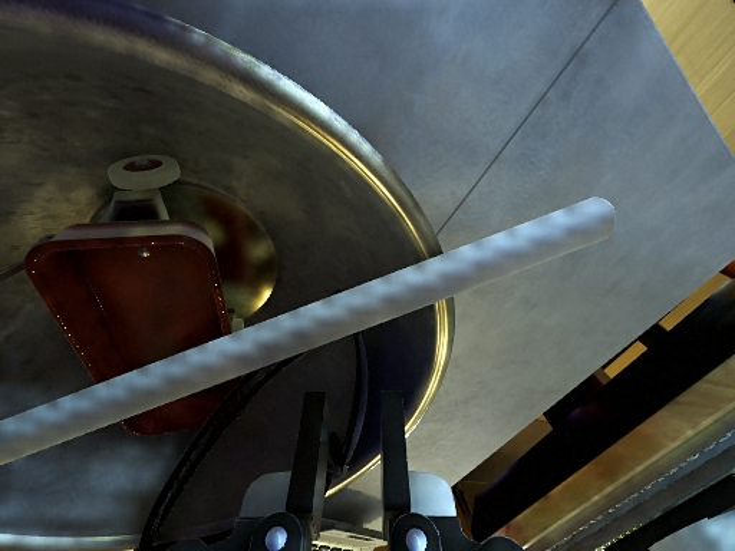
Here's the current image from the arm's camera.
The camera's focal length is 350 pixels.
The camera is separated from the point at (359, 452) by 15.4 cm.
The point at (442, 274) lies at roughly 8.8 cm from the camera.
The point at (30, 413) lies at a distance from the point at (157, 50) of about 9.7 cm.
